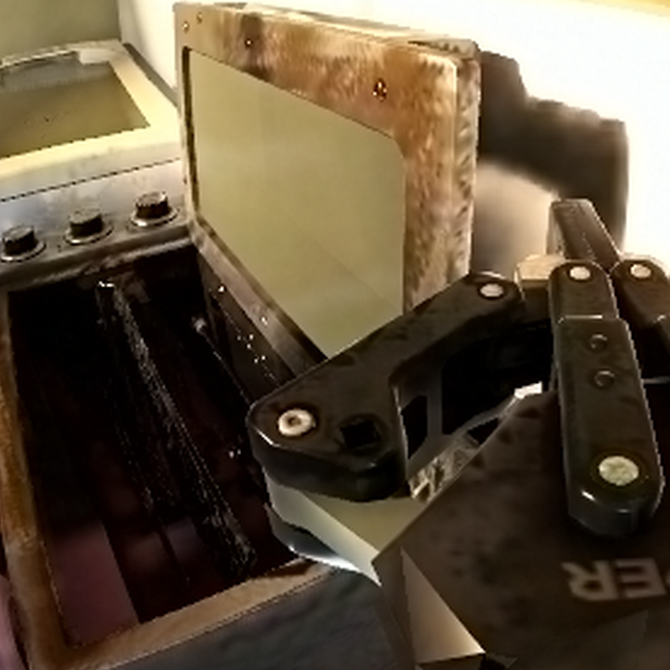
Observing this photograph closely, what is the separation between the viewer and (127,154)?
59.1cm

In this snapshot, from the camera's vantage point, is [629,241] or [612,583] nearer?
[612,583]

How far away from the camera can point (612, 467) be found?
7.2 centimetres

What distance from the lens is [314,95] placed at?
253mm

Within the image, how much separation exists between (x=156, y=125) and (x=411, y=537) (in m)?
0.635

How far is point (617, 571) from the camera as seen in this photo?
0.221 feet

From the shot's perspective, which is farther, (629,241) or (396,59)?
(629,241)

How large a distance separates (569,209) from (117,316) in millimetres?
444

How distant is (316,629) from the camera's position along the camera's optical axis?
0.274m

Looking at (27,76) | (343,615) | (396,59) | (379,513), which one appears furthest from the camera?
(27,76)

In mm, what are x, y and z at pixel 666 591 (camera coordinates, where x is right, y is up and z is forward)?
(36, -31, 64)

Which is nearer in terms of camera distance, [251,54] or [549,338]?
[549,338]

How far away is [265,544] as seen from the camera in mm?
602

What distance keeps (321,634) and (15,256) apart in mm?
378

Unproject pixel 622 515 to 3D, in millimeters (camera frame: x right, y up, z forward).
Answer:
(32, -22, 69)

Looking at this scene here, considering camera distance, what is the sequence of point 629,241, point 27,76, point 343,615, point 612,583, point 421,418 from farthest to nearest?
point 27,76 > point 343,615 > point 629,241 > point 421,418 > point 612,583

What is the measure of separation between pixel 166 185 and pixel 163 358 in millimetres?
182

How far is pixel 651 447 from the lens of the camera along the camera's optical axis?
0.074m

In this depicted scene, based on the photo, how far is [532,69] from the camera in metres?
0.225

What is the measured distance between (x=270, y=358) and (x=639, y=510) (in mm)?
356

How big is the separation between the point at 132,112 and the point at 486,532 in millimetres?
685

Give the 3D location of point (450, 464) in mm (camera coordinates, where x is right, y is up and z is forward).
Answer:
(45, -53, 255)

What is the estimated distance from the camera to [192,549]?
610 mm
